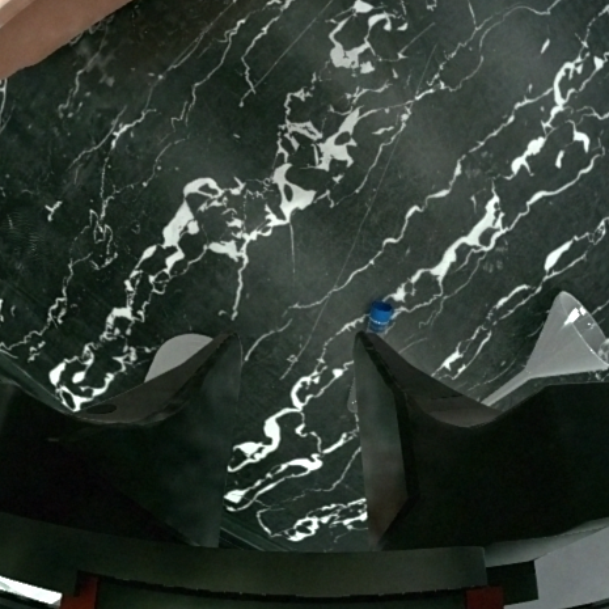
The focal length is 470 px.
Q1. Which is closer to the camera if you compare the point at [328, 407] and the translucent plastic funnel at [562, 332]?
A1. The translucent plastic funnel at [562, 332].

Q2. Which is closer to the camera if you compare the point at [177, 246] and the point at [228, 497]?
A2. The point at [177, 246].

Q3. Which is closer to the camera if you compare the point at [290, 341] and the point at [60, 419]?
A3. The point at [60, 419].

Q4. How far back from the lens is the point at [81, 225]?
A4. Around 0.265 metres.

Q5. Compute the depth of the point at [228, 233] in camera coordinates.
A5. Around 0.270 metres.

